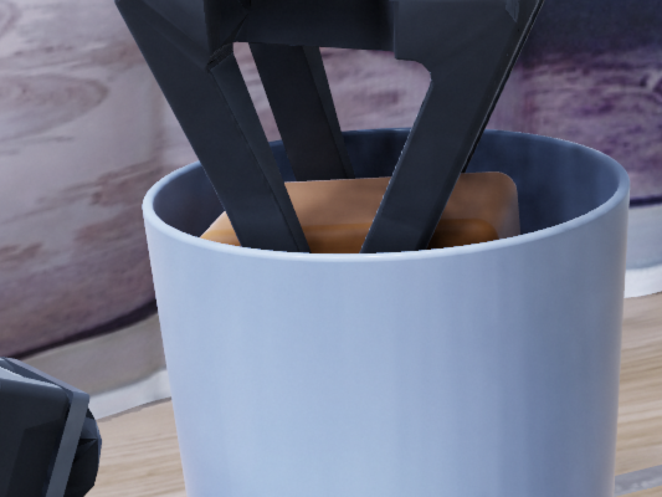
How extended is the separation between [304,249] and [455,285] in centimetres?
3.3

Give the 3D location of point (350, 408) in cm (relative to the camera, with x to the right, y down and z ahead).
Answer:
(0.3, 2.6, 28.6)

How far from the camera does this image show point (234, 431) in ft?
0.979

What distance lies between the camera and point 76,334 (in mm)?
832

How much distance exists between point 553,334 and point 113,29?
51.9 centimetres

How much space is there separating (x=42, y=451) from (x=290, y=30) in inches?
3.05

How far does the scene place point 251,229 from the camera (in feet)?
0.970

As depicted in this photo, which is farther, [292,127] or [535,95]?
[535,95]

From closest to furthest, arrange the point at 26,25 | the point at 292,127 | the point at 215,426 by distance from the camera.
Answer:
the point at 215,426, the point at 292,127, the point at 26,25

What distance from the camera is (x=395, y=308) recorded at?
27.9 centimetres

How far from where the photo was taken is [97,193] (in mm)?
806

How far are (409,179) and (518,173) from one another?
0.234ft

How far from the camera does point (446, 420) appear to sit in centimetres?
28.6

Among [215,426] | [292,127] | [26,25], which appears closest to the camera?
[215,426]

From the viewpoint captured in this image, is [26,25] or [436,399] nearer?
[436,399]

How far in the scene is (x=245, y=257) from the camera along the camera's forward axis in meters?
0.283

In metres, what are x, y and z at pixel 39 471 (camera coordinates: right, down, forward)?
(-0.046, 0.035, 0.270)

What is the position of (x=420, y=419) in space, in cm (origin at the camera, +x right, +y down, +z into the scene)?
(1.5, 2.8, 28.6)

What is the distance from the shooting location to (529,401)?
0.291 metres

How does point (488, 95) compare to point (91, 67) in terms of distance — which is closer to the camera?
point (488, 95)

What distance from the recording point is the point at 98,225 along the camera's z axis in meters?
0.814

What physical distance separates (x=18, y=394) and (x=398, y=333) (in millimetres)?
61

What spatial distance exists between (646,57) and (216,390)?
71.6 centimetres
